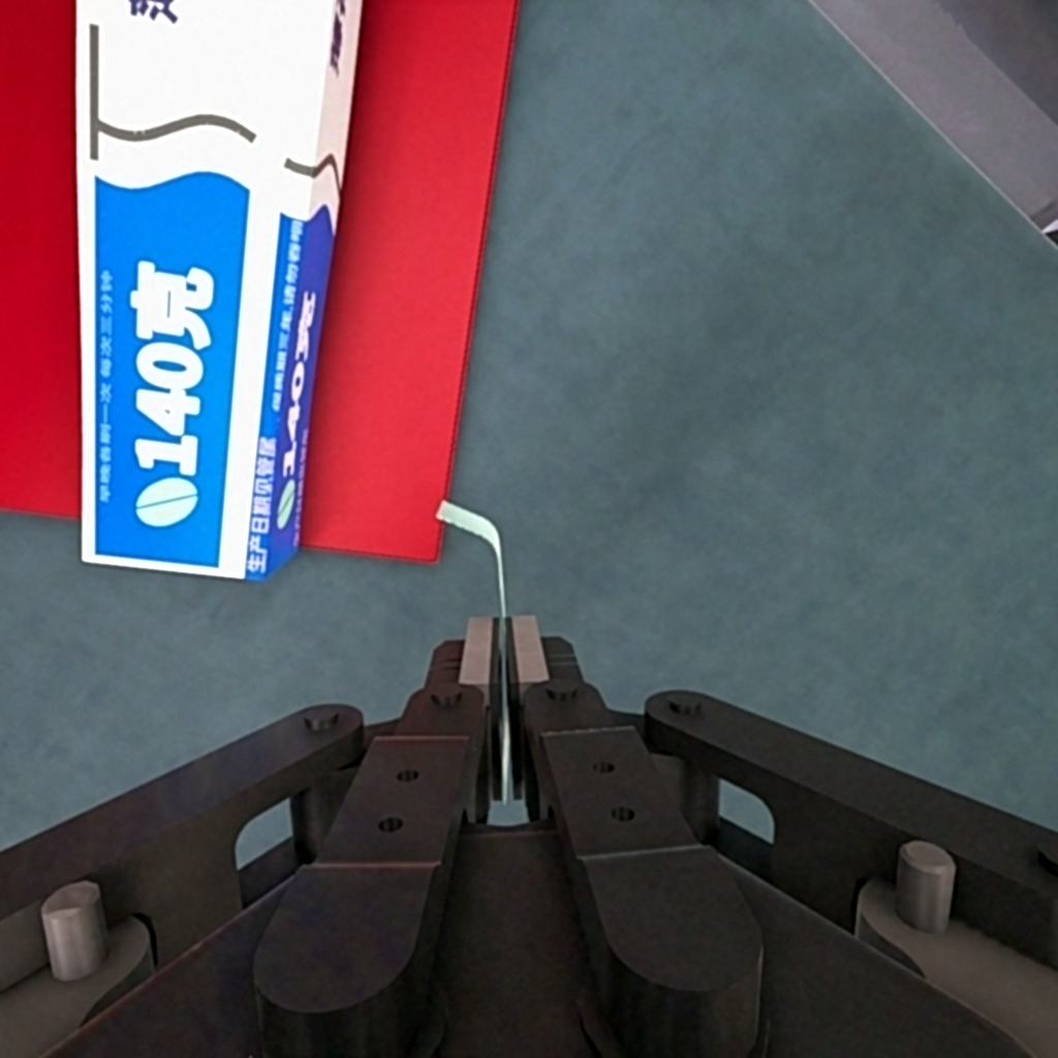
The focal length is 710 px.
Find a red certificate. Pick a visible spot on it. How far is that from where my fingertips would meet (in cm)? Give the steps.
Where the fingertips would meet: at (503, 671), depth ~ 15.1 cm
Red certificate: at (371, 461), depth ~ 23.6 cm
Ahead = object depth - fingertip depth = 23.6 - 15.1 = 8.5 cm
Right of the fingertips ~ -4.7 cm
Down from the fingertips ~ -5.3 cm
Distance = sqrt(ahead**2 + right**2 + down**2) = sqrt(8.5**2 + (-4.7)**2 + (-5.3)**2) = 11.1 cm
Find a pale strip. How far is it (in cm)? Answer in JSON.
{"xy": [481, 524], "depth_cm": 15.2}
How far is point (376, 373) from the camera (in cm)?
23.0
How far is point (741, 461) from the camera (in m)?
0.246
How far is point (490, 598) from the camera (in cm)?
25.3
